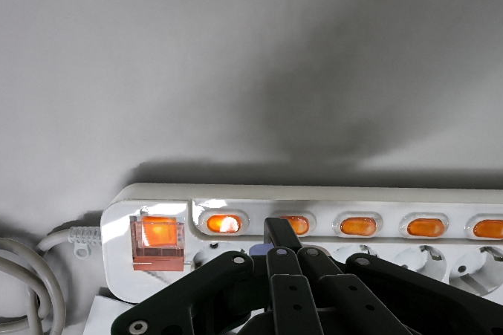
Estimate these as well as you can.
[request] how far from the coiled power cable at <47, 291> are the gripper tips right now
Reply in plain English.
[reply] roughly 0.178 m
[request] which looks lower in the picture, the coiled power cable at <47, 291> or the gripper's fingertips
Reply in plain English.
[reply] The coiled power cable at <47, 291> is lower in the picture.
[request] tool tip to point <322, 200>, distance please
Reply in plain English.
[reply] 0.039 m in a straight line.
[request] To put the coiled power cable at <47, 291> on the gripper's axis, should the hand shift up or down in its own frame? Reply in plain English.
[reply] The gripper should go down.
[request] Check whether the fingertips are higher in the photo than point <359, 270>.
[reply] Yes.
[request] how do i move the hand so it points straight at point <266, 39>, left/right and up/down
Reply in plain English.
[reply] Shift it 0.002 m left and 0.105 m up.
